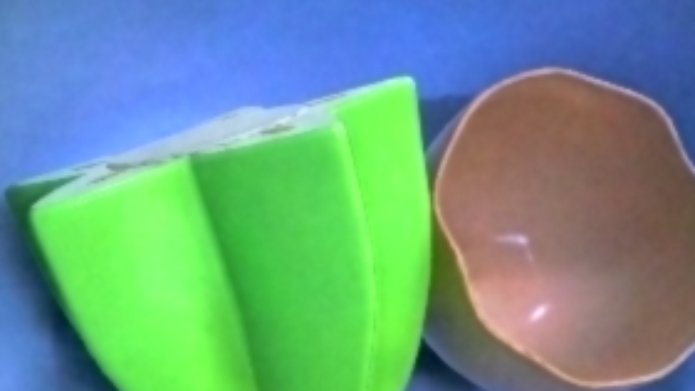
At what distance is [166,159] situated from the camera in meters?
0.13

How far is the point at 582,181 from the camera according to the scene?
0.591ft

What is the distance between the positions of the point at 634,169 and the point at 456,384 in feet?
0.13

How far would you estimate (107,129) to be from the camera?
0.17 meters

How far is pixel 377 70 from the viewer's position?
186 millimetres

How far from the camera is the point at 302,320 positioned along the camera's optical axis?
5.07 inches

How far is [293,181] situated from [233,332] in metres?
0.02

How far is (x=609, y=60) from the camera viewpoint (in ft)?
0.59

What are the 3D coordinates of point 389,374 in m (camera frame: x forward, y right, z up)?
(0.147, 0.005, -0.021)

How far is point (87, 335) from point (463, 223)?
7.1cm

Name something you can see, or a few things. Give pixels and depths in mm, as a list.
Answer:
- green toy food (253, 226): 127 mm
- brown toy (530, 246): 184 mm

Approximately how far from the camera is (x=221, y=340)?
13.2 centimetres

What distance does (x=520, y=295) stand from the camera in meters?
0.18

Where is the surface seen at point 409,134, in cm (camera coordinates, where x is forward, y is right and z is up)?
(14.6, 0.7, 0.7)
